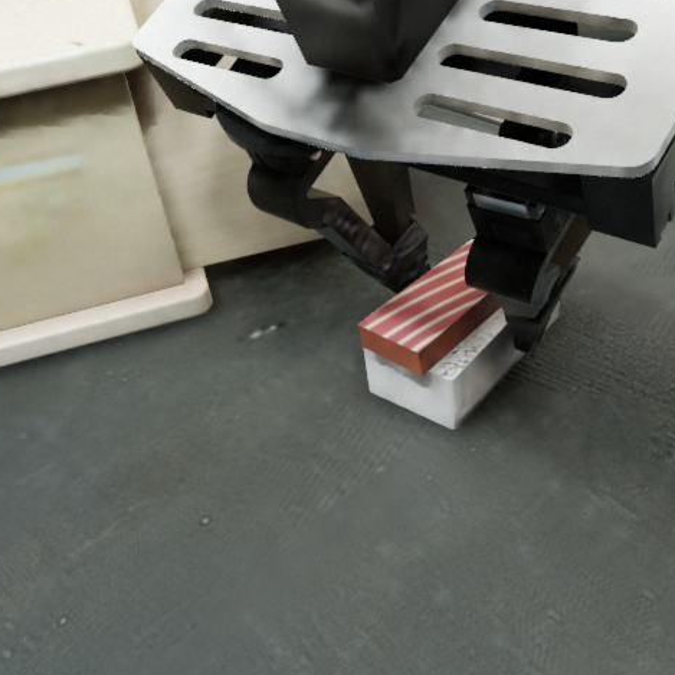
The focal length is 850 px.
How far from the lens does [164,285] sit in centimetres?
33.6

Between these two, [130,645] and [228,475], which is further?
[228,475]

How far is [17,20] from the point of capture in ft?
0.99

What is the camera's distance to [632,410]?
267mm

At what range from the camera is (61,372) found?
12.69 inches

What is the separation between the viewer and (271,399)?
294 mm

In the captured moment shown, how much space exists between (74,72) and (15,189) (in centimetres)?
5.1

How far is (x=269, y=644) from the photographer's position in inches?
8.63

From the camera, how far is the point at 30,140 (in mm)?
290

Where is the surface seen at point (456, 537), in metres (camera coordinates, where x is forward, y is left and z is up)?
(0.238, -0.034, -0.057)

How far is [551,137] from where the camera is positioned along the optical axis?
0.625 feet

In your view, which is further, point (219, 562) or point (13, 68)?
point (13, 68)

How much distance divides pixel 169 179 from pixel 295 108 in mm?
132

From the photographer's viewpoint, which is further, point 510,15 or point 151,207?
point 151,207

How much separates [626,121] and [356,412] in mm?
146

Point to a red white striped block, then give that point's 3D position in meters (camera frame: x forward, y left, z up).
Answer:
[420,318], at (0.263, -0.026, 0.006)

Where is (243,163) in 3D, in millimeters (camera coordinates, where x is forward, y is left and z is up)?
(327, 36, 66)

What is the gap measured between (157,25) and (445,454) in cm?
15.0
